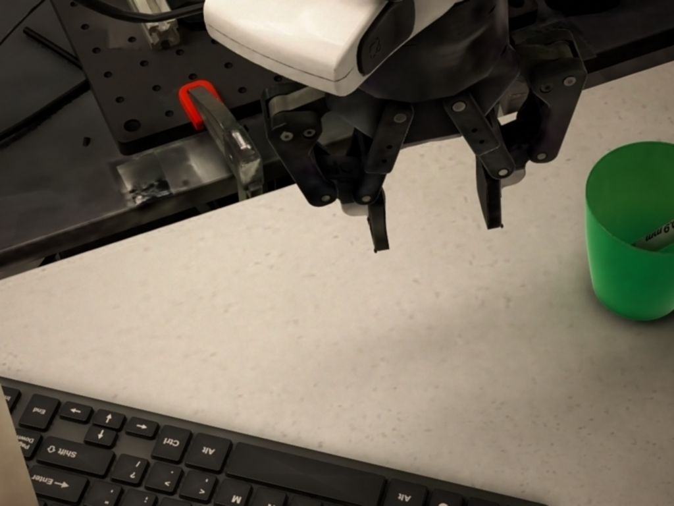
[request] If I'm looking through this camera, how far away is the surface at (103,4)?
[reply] I'd say 0.566 m.
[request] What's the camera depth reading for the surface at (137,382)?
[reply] 0.774 m, roughly.
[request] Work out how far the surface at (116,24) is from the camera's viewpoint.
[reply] It's 0.974 m away.
